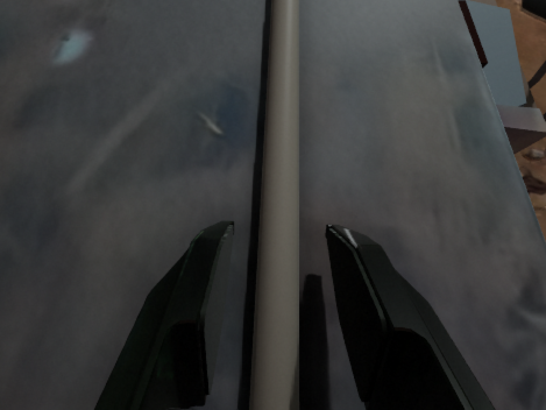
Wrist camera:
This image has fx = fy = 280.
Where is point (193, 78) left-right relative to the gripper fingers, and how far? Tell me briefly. Maybe 47 millimeters left.
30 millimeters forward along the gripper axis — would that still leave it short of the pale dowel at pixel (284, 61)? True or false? True
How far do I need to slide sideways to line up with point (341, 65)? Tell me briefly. Best guess: 34 millimeters right.
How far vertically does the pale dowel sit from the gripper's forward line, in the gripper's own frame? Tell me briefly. 59 millimeters up in the tool frame.
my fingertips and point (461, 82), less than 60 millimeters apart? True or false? False
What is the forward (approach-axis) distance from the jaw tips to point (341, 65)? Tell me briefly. Approx. 78 millimeters.
